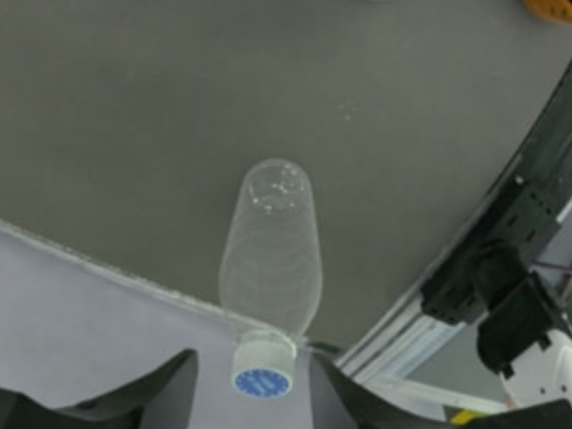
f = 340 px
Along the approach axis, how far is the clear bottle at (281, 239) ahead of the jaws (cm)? 7.5 cm
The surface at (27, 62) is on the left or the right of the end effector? left
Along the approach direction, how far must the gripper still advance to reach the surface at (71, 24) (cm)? 23.4 cm
